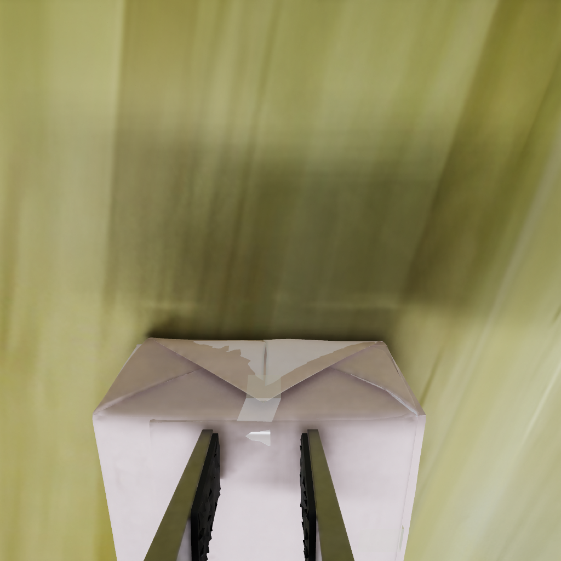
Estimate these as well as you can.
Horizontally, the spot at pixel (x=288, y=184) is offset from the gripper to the right.
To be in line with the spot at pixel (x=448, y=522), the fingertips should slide 10.8 cm right.
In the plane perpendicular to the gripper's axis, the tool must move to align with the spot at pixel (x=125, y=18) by 5.2 cm left and 16.3 cm up.
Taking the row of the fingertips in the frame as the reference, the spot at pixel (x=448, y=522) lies below it.
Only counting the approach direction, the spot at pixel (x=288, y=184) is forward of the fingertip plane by 4.8 cm.
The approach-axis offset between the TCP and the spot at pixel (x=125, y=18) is 3.5 cm.
